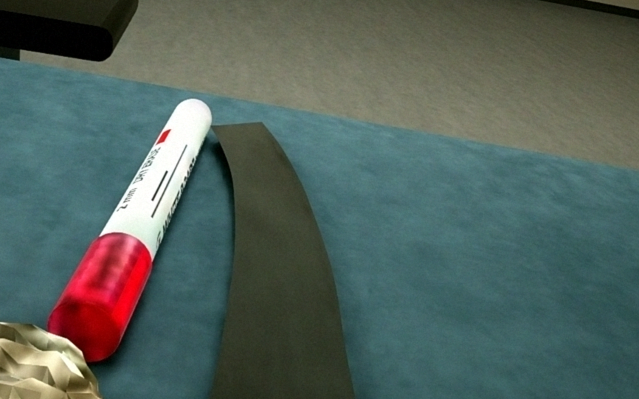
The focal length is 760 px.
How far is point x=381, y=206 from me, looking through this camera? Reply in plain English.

Point x=381, y=206 lies at roughly 27 centimetres from the camera.

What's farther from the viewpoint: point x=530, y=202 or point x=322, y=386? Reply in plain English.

When point x=530, y=202 and point x=322, y=386 are compared by camera distance, the farther is point x=530, y=202.

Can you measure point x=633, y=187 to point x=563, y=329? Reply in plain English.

The Euclidean distance from point x=633, y=187 to point x=563, y=329 measures 15 centimetres.

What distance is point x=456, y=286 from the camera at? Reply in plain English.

The camera depth at point x=456, y=286 is 23 centimetres.

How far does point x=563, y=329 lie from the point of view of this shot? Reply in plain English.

Along the camera's viewing axis, point x=563, y=329 is 22 centimetres out.

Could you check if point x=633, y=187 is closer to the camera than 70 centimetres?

yes

